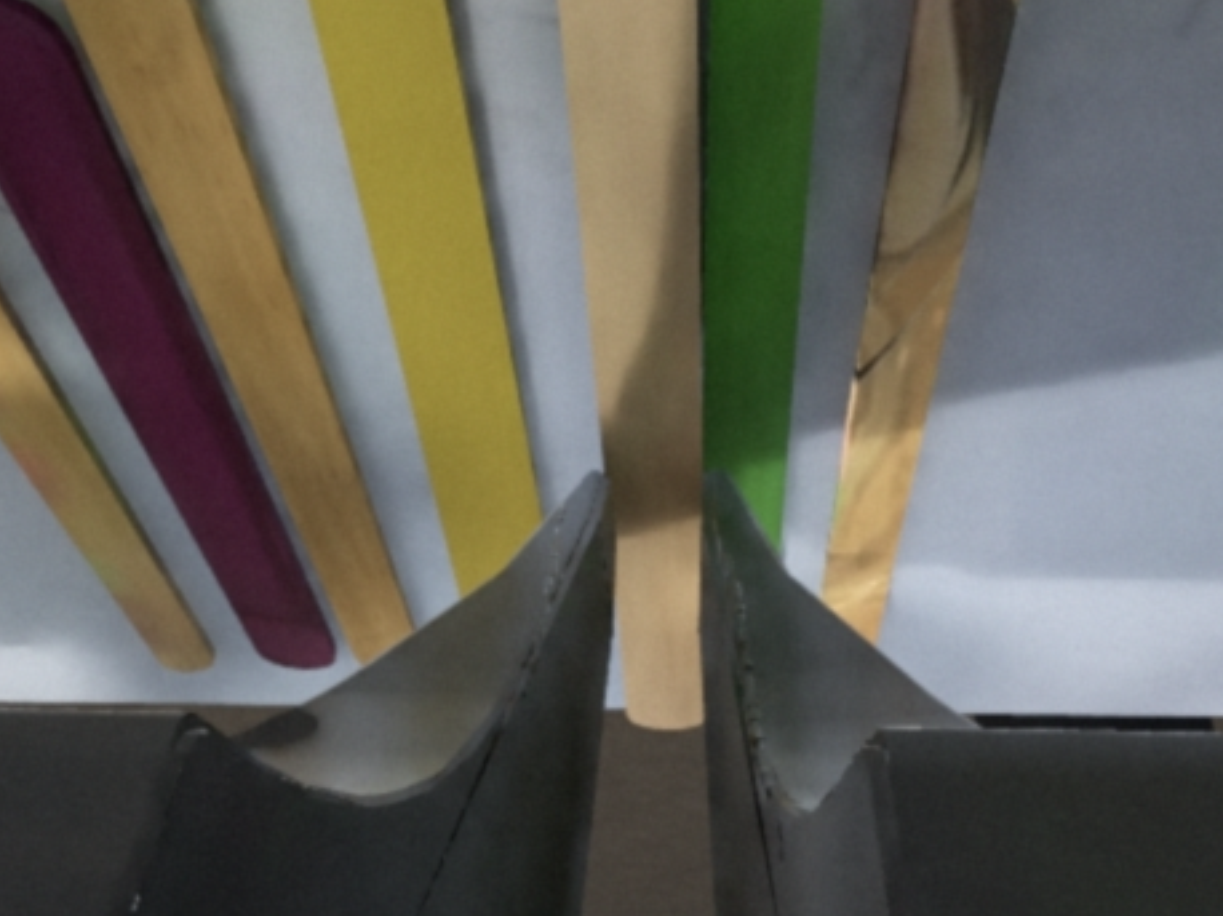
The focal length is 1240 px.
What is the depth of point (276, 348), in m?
0.141
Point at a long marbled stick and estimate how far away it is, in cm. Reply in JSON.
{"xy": [901, 351], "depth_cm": 13.9}
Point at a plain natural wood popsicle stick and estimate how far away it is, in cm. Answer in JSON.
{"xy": [132, 25], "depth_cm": 10.9}
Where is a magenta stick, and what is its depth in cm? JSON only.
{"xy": [62, 161], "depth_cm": 12.1}
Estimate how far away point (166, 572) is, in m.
0.181
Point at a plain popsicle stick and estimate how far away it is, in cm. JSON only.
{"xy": [602, 4], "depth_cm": 9.3}
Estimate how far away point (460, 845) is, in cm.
6.8
